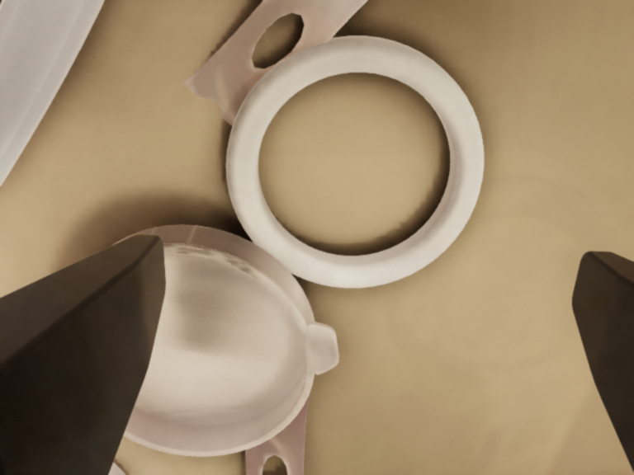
Question: distance from camera to the spot at pixel (348,152)? Give it in mm. Tell me briefly.
Answer: Maybe 163 millimeters.

Question: Give the depth of the spot at pixel (507,96) relative to the camera. Give it in mm. Tell me briefly.
Answer: Close to 159 millimeters.

Question: Which object, the spot at pixel (257,43) or the spot at pixel (35,408), has more distance to the camera? Answer in a sentence.
Answer: That's the spot at pixel (257,43).

